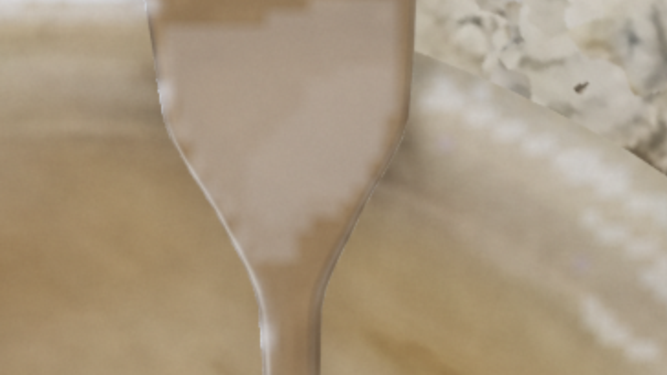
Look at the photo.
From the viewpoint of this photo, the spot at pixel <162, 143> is 13.5 cm away.
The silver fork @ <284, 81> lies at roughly 11.9 cm from the camera.
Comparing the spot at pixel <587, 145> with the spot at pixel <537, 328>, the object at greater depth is the spot at pixel <537, 328>.
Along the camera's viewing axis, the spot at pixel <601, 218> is 11.8 cm out.
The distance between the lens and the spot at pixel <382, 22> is 11.8 cm.
